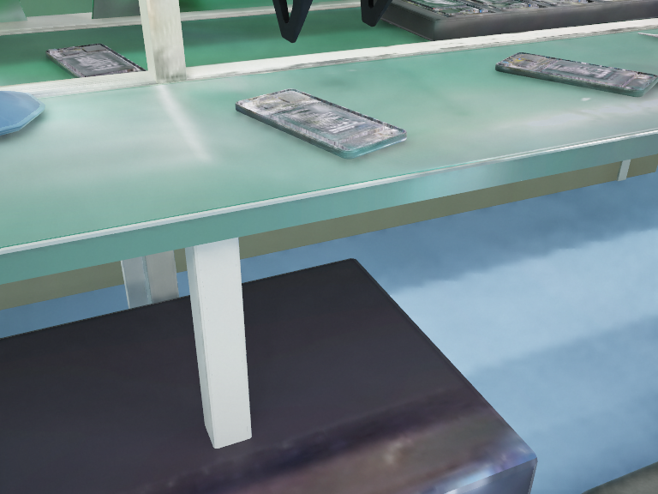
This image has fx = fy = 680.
Range to the spot at pixel x=219, y=322? -> 54.4 cm
the spot at pixel x=375, y=33 vs the disassembled phone at x=551, y=64, which is further away -> The spot at pixel x=375, y=33
Give me the range from the camera to the spot at pixel x=208, y=280. -> 52.2 cm
Estimate the distance that separates the spot at pixel x=208, y=280 and the disassembled phone at x=551, y=64. -> 50.1 cm
Find which of the spot at pixel x=131, y=303 and the spot at pixel x=155, y=262 lies farther from the camera. -> The spot at pixel x=131, y=303
